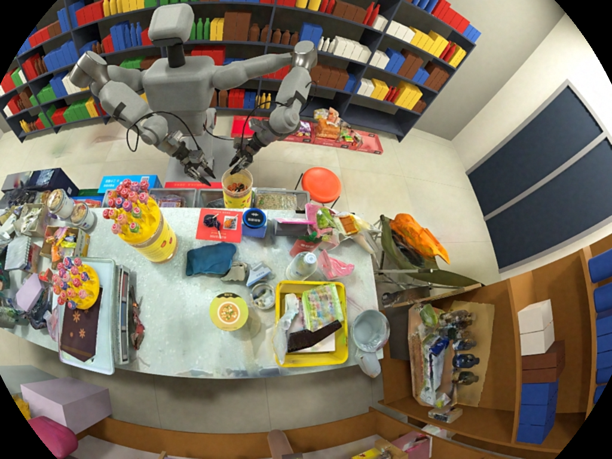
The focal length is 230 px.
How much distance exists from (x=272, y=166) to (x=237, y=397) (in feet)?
6.191

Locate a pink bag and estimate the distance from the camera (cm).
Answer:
(328,265), 72.1 cm

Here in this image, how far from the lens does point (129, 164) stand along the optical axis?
5.511ft

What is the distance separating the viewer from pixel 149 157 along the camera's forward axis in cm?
175.8

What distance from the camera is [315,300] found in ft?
2.065

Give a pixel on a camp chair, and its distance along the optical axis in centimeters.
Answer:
(416, 256), 158.6 centimeters

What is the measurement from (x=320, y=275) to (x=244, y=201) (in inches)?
19.33

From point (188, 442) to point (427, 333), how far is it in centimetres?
168.6

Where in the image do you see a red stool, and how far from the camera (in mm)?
(327, 181), 1597 mm

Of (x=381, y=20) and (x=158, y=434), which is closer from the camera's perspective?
(x=158, y=434)

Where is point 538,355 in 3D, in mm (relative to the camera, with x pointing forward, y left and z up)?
(464, -871, -474)

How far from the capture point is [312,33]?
4.608 ft

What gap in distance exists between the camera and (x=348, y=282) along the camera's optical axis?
0.817 m

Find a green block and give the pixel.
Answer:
(323,313)

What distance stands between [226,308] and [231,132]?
192.8 centimetres

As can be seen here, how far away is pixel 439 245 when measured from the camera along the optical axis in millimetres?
1689

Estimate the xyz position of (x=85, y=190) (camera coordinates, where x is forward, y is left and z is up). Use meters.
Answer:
(1.101, 1.544, 0.275)

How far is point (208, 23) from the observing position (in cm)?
119.8

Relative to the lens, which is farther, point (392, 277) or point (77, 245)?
point (392, 277)

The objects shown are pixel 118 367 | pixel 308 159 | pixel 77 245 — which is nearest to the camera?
pixel 118 367

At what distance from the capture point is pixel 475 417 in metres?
0.738
